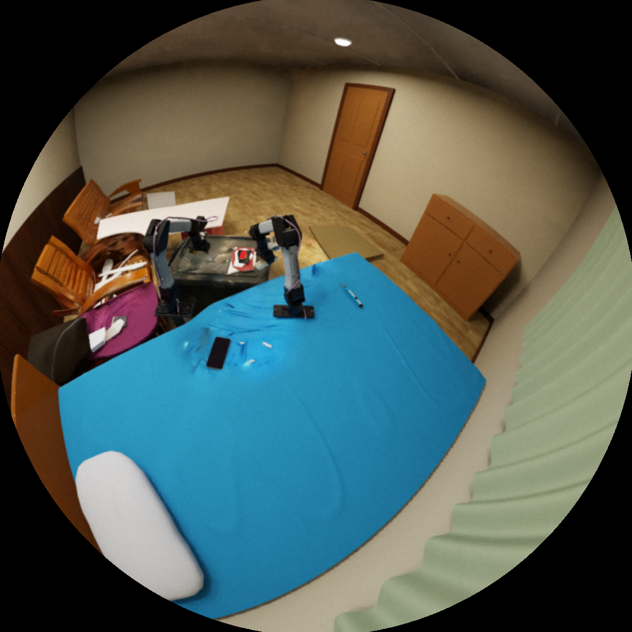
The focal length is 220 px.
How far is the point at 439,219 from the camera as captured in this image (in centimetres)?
189.2

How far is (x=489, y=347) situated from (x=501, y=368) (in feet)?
2.23

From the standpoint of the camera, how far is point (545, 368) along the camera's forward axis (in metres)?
0.45

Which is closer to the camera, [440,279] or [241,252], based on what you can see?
[241,252]

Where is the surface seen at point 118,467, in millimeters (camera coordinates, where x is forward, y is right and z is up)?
(403, -674, -516)

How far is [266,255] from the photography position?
3.715 ft

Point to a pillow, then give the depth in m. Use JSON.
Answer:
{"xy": [124, 471], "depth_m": 0.404}

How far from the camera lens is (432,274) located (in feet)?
7.31

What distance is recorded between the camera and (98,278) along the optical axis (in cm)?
117.7

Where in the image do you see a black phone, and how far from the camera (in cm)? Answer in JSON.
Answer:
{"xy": [220, 358], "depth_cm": 85.7}

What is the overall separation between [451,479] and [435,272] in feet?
7.01

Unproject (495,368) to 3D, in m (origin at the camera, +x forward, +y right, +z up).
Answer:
(1.097, 1.189, -0.350)

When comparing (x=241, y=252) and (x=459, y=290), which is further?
(x=459, y=290)

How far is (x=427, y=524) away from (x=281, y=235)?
3.823 feet

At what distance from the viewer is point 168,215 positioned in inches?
58.06

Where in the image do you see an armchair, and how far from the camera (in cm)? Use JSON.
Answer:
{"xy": [80, 300], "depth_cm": 84.3}

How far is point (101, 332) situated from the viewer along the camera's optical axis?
75.0 cm

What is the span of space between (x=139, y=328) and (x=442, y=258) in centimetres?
263.8

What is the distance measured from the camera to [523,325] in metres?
1.11

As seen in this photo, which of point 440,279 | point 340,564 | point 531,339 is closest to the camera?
point 340,564
